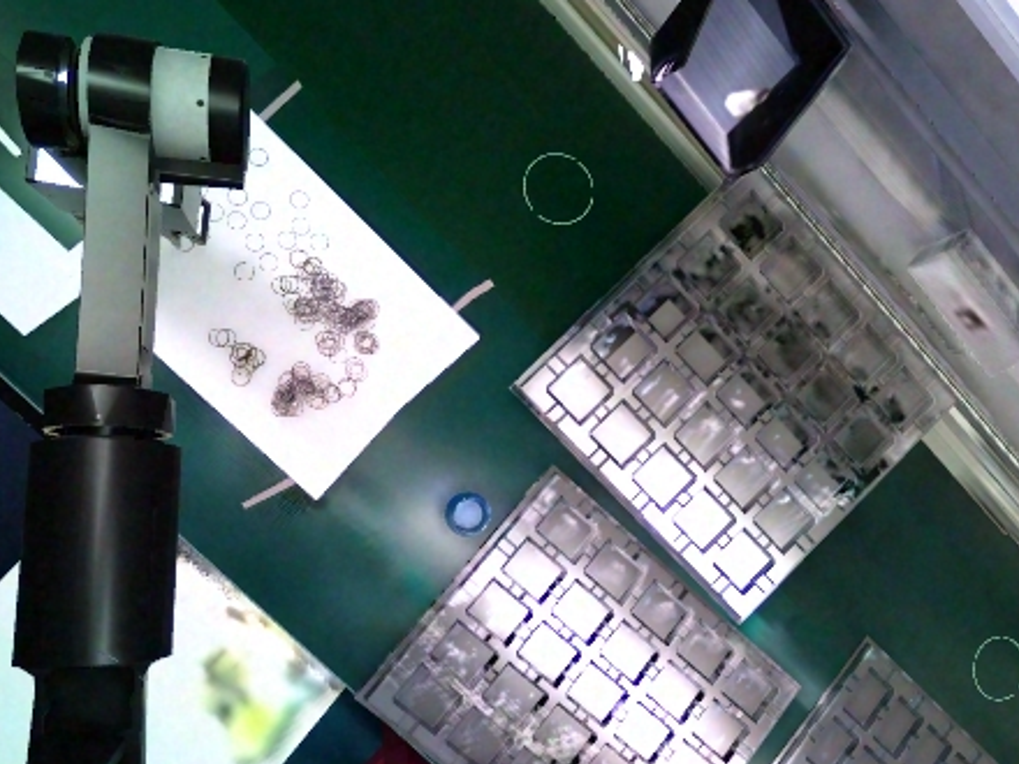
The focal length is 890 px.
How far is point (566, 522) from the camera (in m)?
0.907
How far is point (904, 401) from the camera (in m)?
0.975
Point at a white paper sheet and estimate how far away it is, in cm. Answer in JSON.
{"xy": [330, 445], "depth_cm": 85.6}
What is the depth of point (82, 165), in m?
0.512
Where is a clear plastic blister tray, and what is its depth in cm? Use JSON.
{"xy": [496, 674], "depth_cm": 87.3}
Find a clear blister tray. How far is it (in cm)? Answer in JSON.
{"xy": [732, 424], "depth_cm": 93.3}
